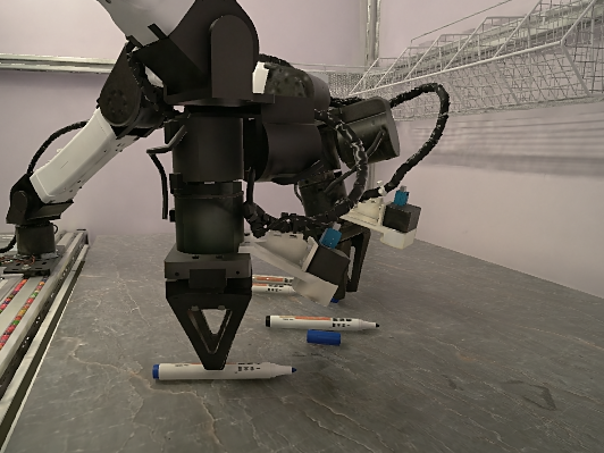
which one is more distant the white mesh basket at (321,76) or the white pen at (341,323)

white mesh basket

I'd like the distance from the camera to pixel (258,49). Report lengths in centimetres.

37

Is it more than 20 cm from the camera to pixel (162,78)?

yes

Pixel (100,295) and pixel (229,63): which one is nearer to the camera?

pixel (229,63)

As seen in the photo, which lies farther from the camera: pixel (176,346) or pixel (410,323)?

pixel (410,323)

Pixel (316,324) — depth? Report lengths in centimetres.

53

Can you estimate how far the white pen at (341,323) is from the white mesh basket at (321,76)? Report lengths in centimetres.

84

